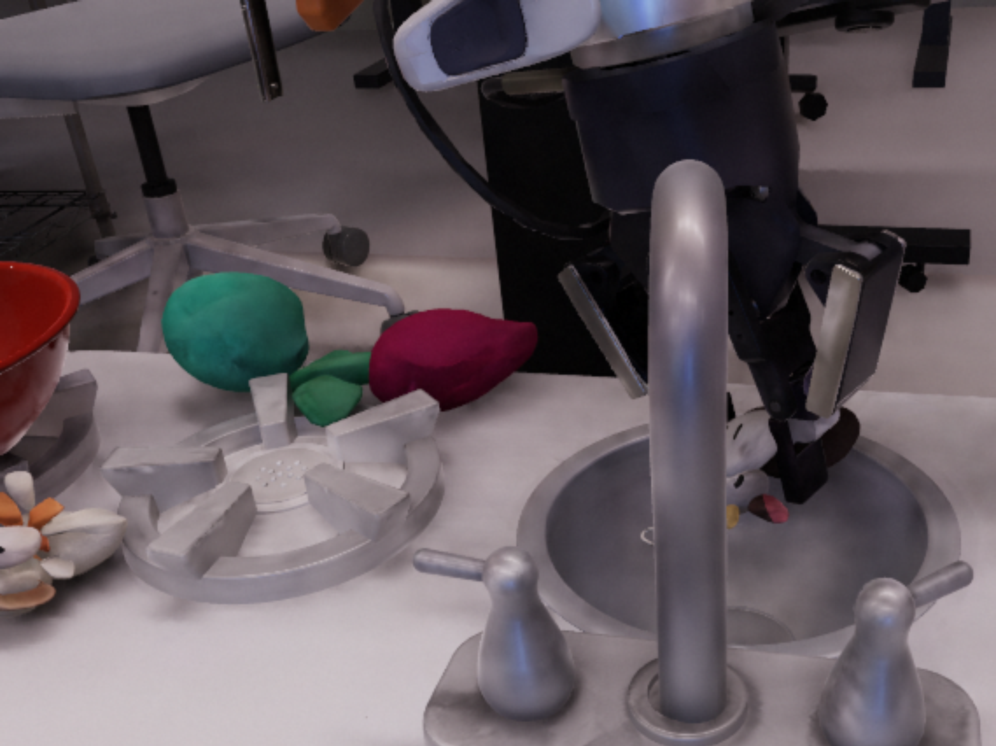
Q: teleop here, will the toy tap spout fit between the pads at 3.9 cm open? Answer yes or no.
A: yes
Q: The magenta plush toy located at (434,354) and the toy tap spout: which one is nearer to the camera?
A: the toy tap spout
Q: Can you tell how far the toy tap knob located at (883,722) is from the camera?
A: about 29.6 cm
